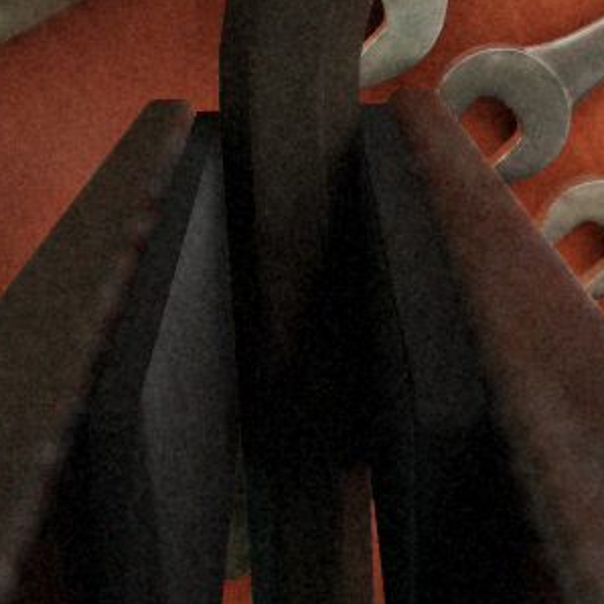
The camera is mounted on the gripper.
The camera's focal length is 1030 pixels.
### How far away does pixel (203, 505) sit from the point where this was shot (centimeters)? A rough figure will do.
Looking through the camera, pixel (203, 505) is about 6 cm away.

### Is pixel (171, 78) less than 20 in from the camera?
Yes.

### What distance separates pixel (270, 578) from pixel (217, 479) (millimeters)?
A straight line from pixel (270, 578) to pixel (217, 479) would be 18 mm long.

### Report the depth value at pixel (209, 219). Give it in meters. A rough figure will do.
The camera sees pixel (209, 219) at a depth of 0.08 m.

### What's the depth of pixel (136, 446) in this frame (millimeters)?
Pixel (136, 446) is at a depth of 43 mm.

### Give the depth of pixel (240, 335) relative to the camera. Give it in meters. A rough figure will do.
The distance between the lens and pixel (240, 335) is 0.08 m.

